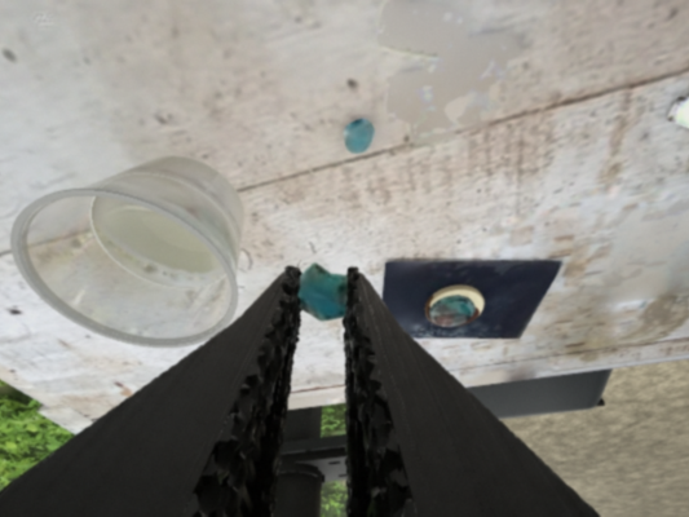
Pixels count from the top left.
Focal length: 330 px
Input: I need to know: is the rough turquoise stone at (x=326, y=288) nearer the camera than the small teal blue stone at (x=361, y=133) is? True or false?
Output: True
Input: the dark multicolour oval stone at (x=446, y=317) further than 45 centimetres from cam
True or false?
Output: False
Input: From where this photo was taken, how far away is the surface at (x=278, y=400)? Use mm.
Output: 78 millimetres
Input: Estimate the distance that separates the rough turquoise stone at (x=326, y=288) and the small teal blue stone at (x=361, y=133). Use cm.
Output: 10 centimetres
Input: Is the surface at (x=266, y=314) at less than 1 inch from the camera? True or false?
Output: False
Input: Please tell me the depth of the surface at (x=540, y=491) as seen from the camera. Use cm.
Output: 3 centimetres
